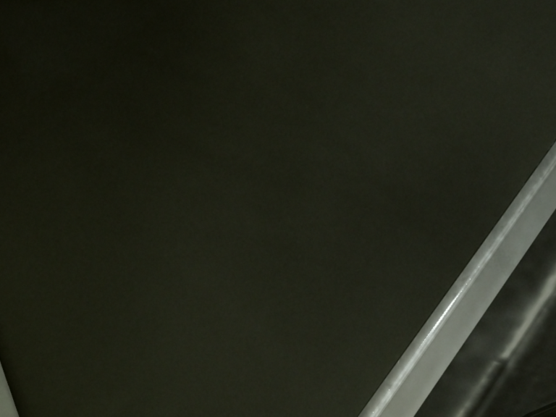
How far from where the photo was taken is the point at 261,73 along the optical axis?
0.266 m

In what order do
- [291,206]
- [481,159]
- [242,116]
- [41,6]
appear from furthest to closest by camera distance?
[481,159], [291,206], [242,116], [41,6]

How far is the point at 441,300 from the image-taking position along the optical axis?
1.284 ft

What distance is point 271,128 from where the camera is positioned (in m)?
0.276

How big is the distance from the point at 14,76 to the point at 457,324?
0.749ft

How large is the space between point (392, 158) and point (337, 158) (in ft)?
0.097

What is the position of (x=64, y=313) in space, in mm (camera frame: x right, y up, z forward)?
(-35, -17, 233)

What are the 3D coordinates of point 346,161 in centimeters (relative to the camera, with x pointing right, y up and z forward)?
(1.5, 1.0, 31.0)

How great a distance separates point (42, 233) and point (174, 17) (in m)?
0.043

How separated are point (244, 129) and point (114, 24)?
0.052 meters

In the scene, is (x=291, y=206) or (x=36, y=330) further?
(x=291, y=206)

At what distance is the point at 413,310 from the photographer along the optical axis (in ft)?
1.231

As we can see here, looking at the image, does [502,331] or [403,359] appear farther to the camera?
[502,331]

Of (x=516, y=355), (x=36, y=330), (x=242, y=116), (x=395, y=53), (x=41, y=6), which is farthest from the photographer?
(x=516, y=355)

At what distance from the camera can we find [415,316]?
377mm

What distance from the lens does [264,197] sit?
0.282 metres

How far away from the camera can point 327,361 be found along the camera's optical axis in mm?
335

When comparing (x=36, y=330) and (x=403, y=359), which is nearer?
(x=36, y=330)

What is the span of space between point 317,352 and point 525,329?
327mm

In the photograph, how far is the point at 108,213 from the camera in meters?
0.235

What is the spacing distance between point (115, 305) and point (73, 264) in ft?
0.058

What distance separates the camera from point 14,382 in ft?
0.747

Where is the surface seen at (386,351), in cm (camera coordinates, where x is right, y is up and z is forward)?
(2.8, -3.7, 36.7)
